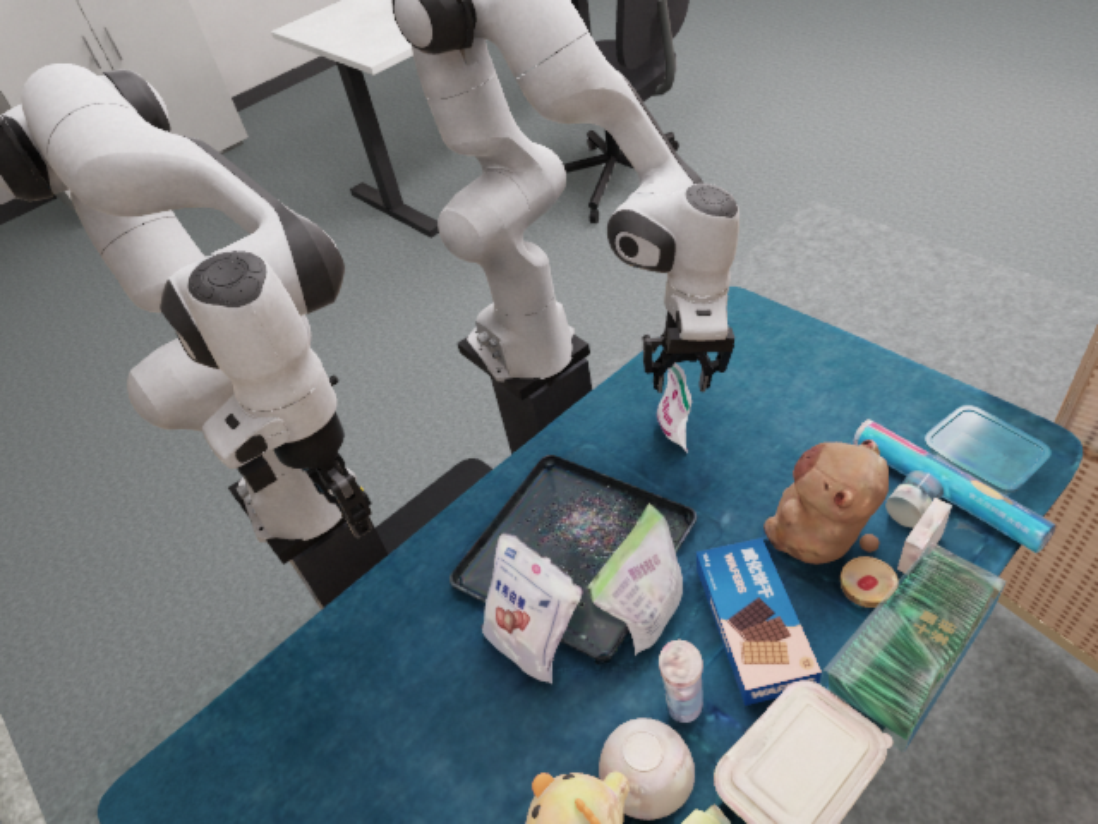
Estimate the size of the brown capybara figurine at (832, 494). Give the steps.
True size ≈ 18.2 cm
Edges: (799, 559), (859, 444)
Size in pixels = √((859 − 799)² + (559 − 444)²) = 130 px
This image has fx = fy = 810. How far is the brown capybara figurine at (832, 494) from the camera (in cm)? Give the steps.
Depth = focal length × true size ÷ size in pixels = 810 × 18.2 ÷ 130 = 113.4 cm
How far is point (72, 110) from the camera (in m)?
0.853
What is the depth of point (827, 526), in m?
1.082
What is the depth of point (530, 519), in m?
1.297
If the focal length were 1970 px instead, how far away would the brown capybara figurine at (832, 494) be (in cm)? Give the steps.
Depth = focal length × true size ÷ size in pixels = 1970 × 18.2 ÷ 130 = 275.8 cm
